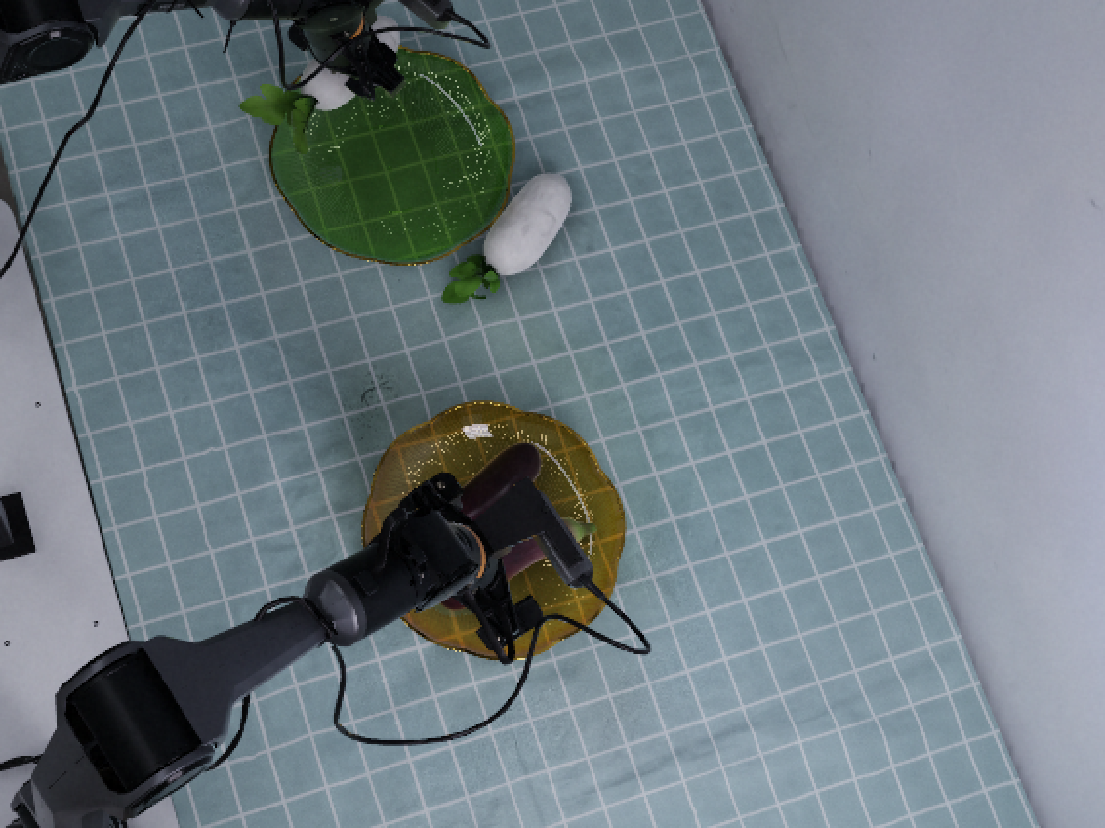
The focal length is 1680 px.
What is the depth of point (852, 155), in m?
1.627
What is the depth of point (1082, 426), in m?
1.370
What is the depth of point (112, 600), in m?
1.549
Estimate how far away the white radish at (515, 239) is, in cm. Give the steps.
Physical span ≈ 16.3 cm
Opposite edges: (462, 302), (566, 181)
Apparent span = √((566 - 462)² + (302 - 181)²) = 160 px
Distance = focal length × physical span / apparent span = 1680 × 16.3 / 160 = 171.2 cm
